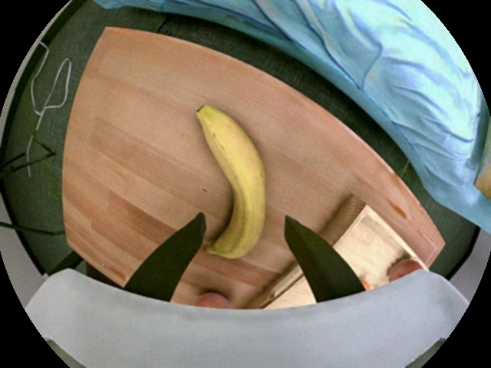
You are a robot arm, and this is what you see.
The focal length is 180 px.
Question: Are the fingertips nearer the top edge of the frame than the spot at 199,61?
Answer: No.

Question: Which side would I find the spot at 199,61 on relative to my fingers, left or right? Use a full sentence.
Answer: From the hand's current position, the spot at 199,61 is to the left.

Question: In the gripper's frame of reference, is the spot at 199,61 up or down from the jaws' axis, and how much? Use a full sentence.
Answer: From the hand camera's perspective, the spot at 199,61 is offset from the gripper centerline by 15.3 centimeters up.

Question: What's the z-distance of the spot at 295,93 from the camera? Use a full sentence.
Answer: From the viewpoint of this photo, the spot at 295,93 is 16.4 centimeters away.

